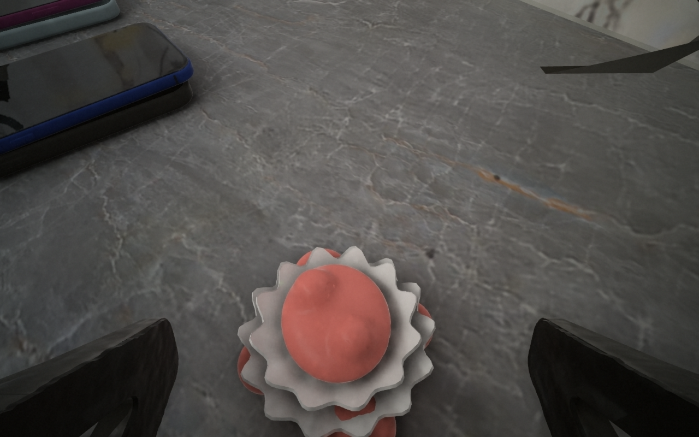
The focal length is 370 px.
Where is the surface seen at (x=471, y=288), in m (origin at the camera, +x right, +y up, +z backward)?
(0.047, -0.027, -0.141)

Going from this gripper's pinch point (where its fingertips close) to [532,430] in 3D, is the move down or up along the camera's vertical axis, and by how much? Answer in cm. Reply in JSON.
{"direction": "down", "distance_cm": 3.3}

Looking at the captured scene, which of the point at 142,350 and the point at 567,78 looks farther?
the point at 567,78

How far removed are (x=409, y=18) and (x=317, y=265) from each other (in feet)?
0.794

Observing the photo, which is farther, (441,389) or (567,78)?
(567,78)

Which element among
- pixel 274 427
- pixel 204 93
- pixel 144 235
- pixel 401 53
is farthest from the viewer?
pixel 401 53

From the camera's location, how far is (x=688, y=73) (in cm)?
22.9

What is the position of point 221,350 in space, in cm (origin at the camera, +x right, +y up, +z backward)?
(-4.4, -4.6, -12.8)

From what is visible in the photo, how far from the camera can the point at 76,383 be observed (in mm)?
62

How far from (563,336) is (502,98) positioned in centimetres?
17.1

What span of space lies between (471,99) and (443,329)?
0.143 m

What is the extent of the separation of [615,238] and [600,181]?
0.034 m

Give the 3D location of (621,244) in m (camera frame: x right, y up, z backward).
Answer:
(0.113, -0.011, -0.153)

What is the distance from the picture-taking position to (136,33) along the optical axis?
0.227 metres

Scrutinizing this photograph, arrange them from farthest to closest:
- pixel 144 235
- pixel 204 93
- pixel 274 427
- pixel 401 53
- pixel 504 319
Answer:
1. pixel 401 53
2. pixel 204 93
3. pixel 144 235
4. pixel 504 319
5. pixel 274 427

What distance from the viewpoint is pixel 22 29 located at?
253 mm

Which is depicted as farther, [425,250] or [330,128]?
[330,128]

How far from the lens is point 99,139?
0.194 meters

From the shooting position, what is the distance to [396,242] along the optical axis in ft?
0.507

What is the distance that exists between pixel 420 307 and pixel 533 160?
114 mm

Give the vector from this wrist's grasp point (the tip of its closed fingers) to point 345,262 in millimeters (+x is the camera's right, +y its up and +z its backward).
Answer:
(-2, 18, -13)

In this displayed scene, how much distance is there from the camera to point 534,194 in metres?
0.170

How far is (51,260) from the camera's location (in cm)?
15.1

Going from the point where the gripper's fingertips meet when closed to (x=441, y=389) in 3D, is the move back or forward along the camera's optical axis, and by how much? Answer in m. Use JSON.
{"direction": "forward", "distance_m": 0.023}

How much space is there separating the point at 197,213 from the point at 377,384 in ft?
0.376

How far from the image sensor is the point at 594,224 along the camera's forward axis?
0.159 meters

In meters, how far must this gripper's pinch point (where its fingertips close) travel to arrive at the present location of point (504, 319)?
0.067
